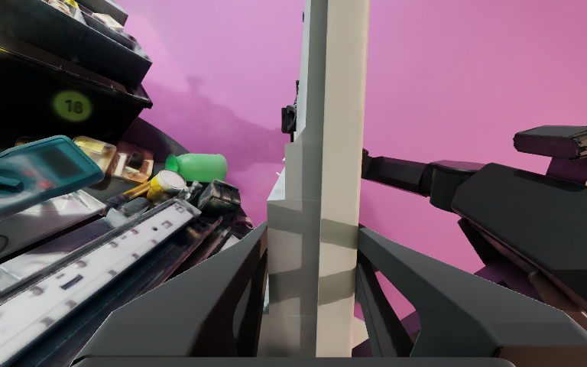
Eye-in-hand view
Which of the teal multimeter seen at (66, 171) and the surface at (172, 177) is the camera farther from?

The surface at (172, 177).

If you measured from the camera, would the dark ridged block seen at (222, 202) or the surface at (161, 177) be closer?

The nearer one is the surface at (161, 177).

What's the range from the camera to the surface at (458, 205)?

The depth is 41.1 cm.

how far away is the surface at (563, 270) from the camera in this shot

The surface at (563, 270) sits about 23.2 cm away.

